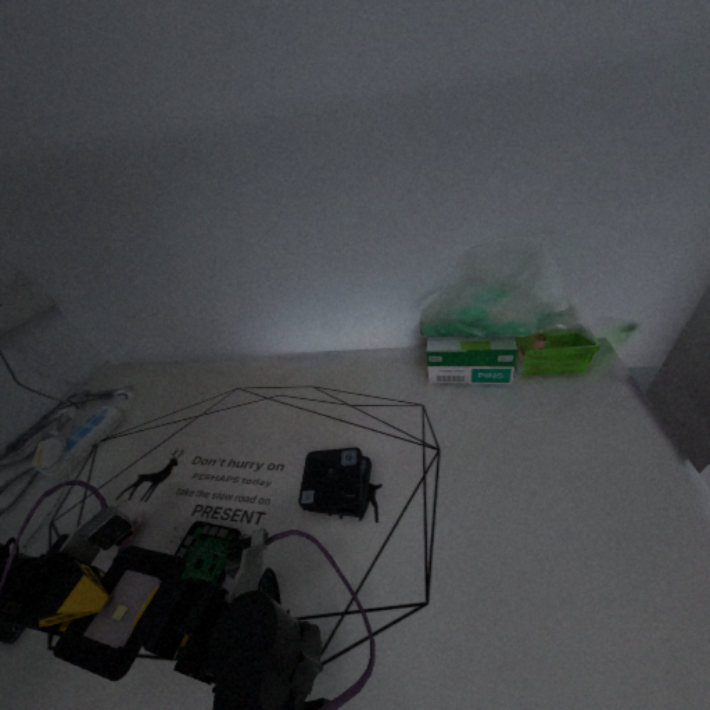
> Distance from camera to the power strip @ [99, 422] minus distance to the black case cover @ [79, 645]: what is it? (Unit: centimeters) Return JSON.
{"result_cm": 51.7}
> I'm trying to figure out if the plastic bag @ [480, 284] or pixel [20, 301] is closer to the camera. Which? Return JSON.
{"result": "plastic bag @ [480, 284]"}
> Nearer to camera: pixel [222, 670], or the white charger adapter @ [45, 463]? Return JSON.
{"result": "pixel [222, 670]"}
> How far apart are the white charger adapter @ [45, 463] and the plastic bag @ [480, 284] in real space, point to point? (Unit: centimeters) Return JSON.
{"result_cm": 110.0}
